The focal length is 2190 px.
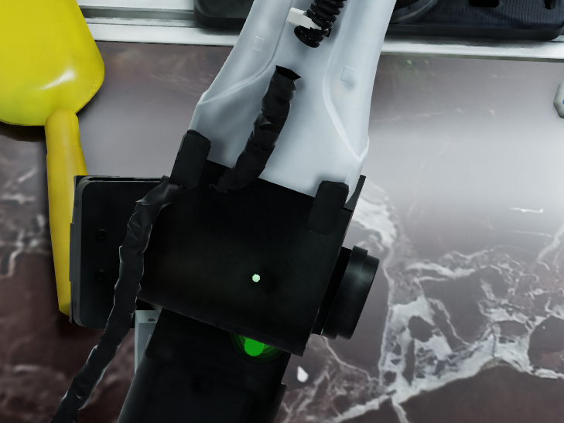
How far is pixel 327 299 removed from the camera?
33.54 inches

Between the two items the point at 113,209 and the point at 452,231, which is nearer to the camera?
the point at 113,209

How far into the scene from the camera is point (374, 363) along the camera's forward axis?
1.115 m

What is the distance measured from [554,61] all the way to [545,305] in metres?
0.139

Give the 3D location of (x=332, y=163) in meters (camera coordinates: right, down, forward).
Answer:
(0.018, -0.017, 0.781)

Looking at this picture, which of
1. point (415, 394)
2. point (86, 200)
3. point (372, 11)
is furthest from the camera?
point (415, 394)

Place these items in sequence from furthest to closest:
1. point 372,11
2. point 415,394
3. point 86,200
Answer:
point 415,394
point 86,200
point 372,11

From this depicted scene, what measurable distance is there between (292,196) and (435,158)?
37.8 cm

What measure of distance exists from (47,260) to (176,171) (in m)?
0.344

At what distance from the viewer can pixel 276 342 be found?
0.810 m

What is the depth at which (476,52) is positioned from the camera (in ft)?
3.858

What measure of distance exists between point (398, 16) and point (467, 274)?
5.58 inches

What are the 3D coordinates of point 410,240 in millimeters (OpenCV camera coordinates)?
(67, 15, 1138)

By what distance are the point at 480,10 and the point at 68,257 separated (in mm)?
260

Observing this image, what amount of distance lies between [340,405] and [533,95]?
7.96 inches

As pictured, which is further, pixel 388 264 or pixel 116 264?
pixel 388 264

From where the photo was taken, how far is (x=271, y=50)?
2.548 feet

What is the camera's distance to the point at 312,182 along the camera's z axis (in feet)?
2.571

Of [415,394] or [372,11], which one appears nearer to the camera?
[372,11]

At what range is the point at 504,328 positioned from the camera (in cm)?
112.6

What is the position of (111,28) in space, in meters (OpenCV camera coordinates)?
(-0.091, -0.098, 1.165)

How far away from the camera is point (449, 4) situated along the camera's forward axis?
1.168 meters

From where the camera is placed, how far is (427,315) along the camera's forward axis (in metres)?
1.125
